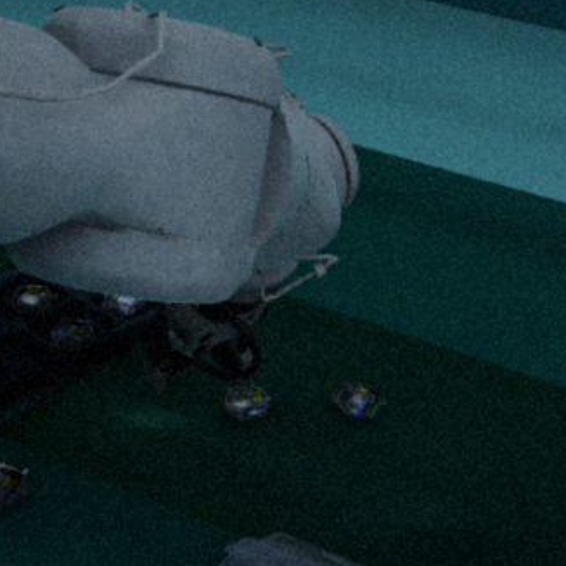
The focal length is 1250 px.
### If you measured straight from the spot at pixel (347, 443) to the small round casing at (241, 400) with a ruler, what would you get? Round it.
10 cm.

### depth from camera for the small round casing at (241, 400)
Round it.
107 cm.

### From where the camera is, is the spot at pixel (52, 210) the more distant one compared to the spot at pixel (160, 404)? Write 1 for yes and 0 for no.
0

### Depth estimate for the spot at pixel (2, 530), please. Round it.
96 cm.

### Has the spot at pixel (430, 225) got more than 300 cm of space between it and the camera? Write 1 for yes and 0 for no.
0

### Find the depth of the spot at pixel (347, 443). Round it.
105 cm.

